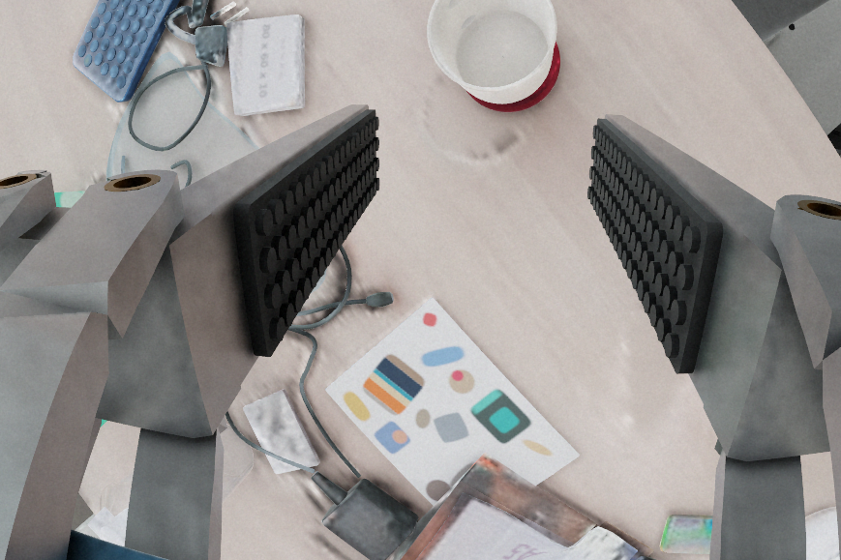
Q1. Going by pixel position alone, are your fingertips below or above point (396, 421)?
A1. above

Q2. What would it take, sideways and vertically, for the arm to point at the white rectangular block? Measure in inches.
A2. 7.6 to the left; 0.0 up

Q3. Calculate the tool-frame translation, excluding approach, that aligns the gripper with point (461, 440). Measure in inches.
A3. 1.2 to the left; 13.1 down

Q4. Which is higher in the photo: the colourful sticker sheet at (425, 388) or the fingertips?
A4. the fingertips

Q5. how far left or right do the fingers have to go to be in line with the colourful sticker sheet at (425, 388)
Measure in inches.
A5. 2.5 to the left

